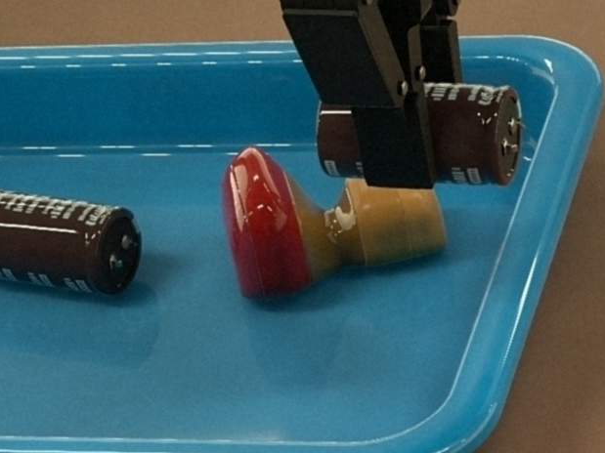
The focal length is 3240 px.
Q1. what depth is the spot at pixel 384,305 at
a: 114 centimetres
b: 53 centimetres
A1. a

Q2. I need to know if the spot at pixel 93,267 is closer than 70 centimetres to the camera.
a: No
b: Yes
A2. a

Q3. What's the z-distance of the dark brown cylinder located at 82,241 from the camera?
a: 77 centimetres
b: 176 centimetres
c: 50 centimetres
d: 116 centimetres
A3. d

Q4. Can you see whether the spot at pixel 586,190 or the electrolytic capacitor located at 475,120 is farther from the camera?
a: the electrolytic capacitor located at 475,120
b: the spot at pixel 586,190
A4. b

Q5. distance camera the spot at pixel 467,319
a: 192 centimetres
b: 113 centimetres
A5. b

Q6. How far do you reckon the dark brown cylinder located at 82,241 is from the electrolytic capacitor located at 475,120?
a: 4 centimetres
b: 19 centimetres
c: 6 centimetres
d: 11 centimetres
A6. b

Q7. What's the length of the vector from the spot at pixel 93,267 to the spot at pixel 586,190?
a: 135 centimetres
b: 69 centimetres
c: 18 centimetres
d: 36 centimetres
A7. c

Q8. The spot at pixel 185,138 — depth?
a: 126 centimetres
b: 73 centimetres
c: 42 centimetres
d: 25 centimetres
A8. a

